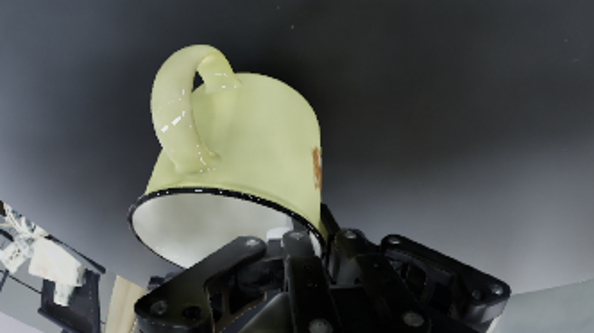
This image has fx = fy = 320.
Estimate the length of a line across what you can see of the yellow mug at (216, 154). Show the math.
Actual span: about 7.9 cm
Opposite edges: (157, 158), (319, 148)
Span in pixels = sqrt((319 - 157)^2 + (158 - 148)^2) = 162 px
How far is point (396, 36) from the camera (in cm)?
13.8
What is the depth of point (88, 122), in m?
0.240
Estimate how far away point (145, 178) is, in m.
0.296
